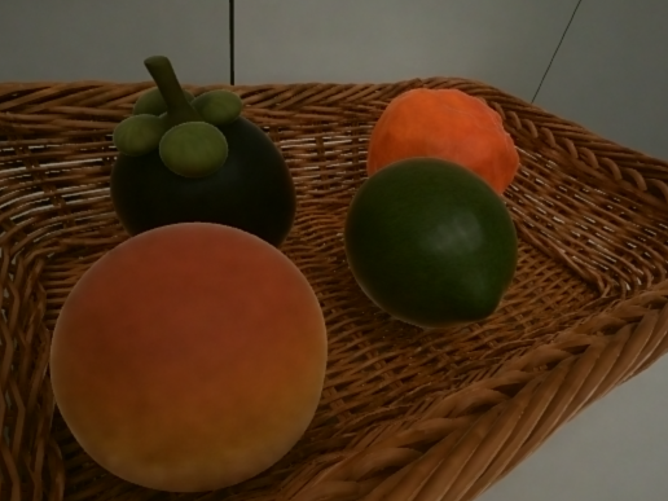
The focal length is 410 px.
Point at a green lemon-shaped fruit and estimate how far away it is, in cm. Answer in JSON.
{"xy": [440, 249], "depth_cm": 12.4}
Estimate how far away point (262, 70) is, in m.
0.34
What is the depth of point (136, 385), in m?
0.08
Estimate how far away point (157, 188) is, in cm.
12.5
